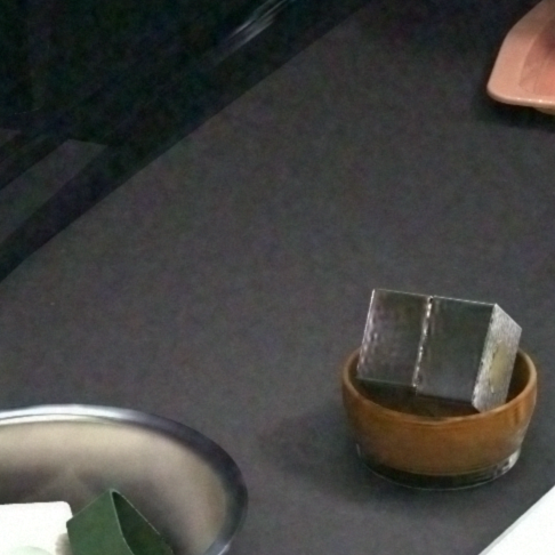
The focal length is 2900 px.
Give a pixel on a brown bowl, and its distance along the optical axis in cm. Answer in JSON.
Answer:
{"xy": [388, 457], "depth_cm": 96.9}

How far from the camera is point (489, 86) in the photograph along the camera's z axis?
123.6cm

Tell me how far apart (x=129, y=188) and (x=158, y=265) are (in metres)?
0.067

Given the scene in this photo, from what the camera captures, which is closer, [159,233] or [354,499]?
[354,499]

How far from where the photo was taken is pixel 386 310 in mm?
968

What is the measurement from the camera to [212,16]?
129.7 centimetres

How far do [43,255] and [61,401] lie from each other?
0.375ft

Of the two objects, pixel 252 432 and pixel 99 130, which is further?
pixel 99 130

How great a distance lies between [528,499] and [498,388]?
1.53 inches

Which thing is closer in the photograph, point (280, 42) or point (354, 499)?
point (354, 499)

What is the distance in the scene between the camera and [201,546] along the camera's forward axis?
35.98 inches

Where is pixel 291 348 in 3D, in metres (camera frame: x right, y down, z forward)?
(0.005, 0.026, 1.063)

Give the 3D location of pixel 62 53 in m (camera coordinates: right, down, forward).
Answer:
(-0.097, -0.102, 1.316)

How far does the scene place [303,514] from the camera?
0.962 metres

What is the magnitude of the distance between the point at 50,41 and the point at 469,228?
10.63 inches

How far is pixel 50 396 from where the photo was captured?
1036mm

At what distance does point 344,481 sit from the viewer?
0.980 metres

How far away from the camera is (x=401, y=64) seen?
50.86 inches
